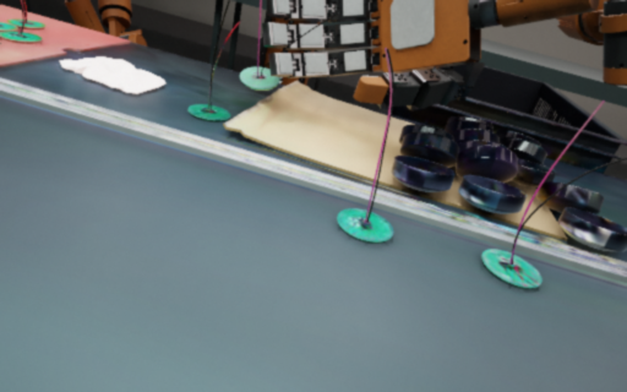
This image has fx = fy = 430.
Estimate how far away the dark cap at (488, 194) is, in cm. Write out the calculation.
Real span ≈ 7.3 cm
Endpoints: (460, 185), (522, 205)
Span in the image = √((522 − 460)² + (205 − 185)²) = 65 px
Depth = focal length × real span ÷ span in the image = 430 × 7.3 ÷ 65 = 48.3 cm
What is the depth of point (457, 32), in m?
0.513
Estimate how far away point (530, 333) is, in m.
0.356
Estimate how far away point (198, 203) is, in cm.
41.5
